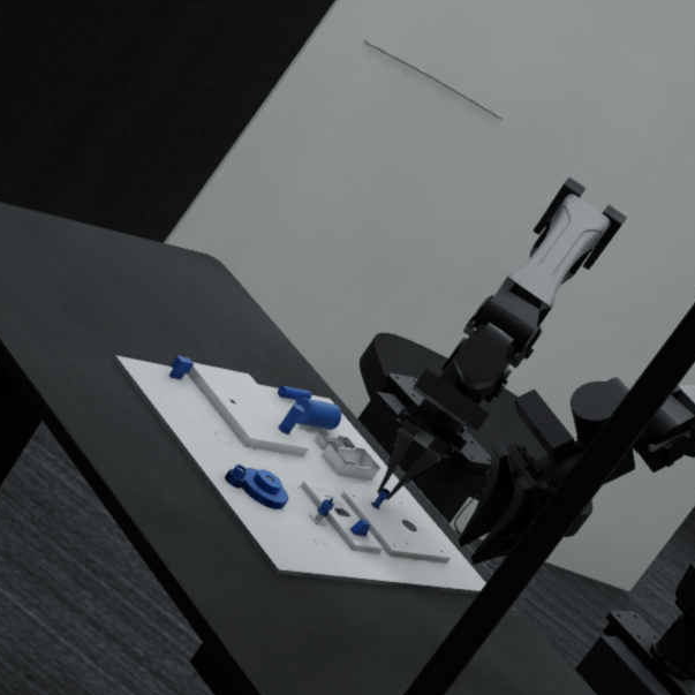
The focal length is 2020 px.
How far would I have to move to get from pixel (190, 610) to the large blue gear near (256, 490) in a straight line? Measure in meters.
0.28 metres.
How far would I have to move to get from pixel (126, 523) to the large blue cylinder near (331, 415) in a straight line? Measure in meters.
0.51 metres.
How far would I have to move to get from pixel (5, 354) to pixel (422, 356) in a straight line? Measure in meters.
1.77 metres.
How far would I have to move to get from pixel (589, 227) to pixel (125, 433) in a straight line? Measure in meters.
0.66 metres.
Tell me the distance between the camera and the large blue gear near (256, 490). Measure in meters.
2.30 metres.
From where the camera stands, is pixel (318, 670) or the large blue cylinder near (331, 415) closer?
Pixel (318, 670).
